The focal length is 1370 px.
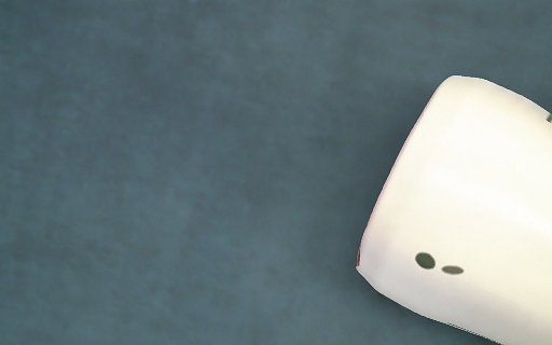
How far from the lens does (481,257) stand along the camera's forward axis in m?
0.342

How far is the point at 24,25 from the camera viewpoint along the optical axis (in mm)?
430

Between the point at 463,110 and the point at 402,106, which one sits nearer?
the point at 463,110

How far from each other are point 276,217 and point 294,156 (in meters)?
0.019

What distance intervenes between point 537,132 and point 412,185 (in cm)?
3.6

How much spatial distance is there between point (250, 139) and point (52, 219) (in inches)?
2.56

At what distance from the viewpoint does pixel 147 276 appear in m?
0.410

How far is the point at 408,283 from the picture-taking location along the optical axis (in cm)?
35.4

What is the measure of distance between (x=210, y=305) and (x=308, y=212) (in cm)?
4.0

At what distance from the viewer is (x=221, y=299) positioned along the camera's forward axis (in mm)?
407

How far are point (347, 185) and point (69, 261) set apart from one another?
0.285 feet

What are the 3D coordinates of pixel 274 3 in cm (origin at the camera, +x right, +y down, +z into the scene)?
(-0.1, -5.2, 42.3)

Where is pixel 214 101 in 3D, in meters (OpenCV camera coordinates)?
(-0.019, -0.022, 0.419)

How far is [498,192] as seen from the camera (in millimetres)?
339

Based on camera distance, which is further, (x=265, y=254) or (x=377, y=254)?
(x=265, y=254)

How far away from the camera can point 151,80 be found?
422mm

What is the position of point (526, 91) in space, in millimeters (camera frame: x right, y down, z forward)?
(75, -24, 410)

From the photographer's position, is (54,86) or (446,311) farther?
(54,86)

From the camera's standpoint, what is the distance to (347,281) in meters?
0.404

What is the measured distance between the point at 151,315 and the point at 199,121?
0.199 ft

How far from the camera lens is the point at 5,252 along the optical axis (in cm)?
41.6
